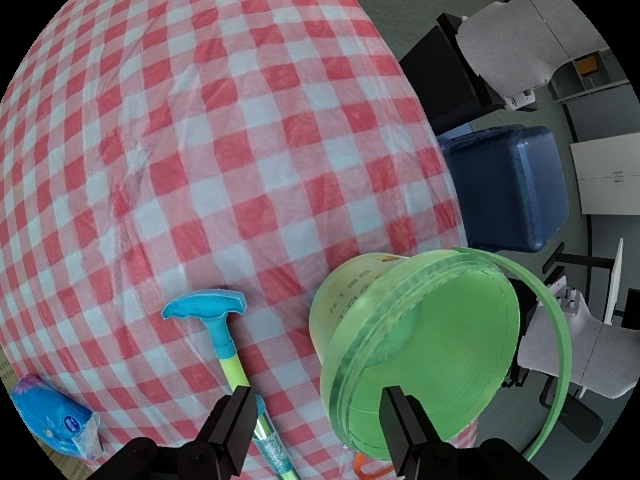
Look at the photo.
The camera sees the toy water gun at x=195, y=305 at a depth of 17.1 centimetres.
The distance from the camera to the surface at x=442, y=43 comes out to 24.8 centimetres.
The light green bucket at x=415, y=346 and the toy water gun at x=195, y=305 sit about 21.5 centimetres from each other.
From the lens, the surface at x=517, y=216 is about 29.1 centimetres away.
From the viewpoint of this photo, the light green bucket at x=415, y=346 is 22.1 centimetres away.
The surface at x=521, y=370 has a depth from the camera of 29.6 centimetres.
